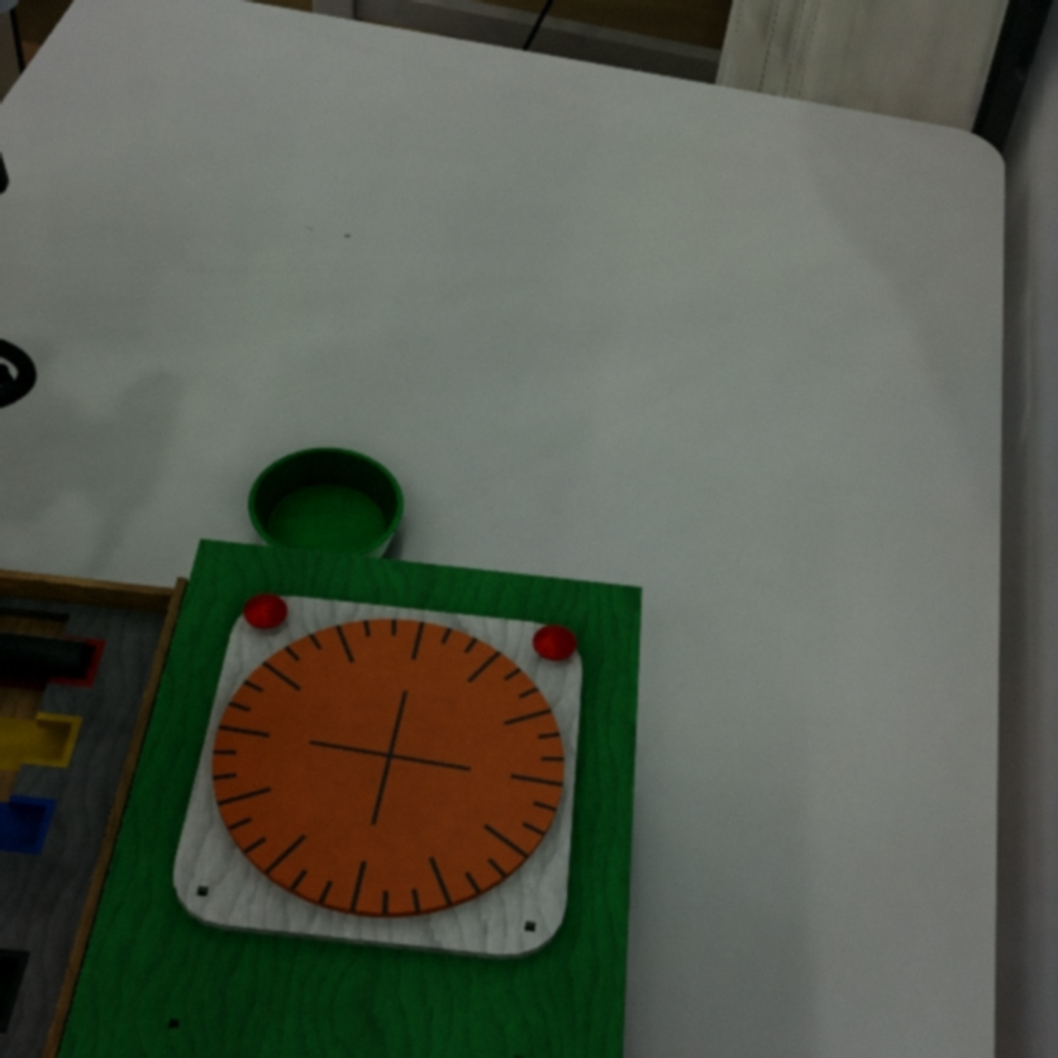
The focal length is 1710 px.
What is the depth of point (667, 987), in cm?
66.6
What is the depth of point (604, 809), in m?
0.586
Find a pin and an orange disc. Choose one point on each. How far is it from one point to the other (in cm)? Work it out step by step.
Pin: at (554, 640), depth ≈ 62.1 cm
Orange disc: at (399, 812), depth ≈ 57.0 cm
Gap in the image plane ≈ 7.5 cm
Depth gap = 62.1 - 57.0 = 5.1 cm
Distance = sqrt(gap in the image plane^2 + depth gap^2) = sqrt(7.5^2 + 5.1^2) = 9.1 cm
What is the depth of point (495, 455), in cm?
85.1
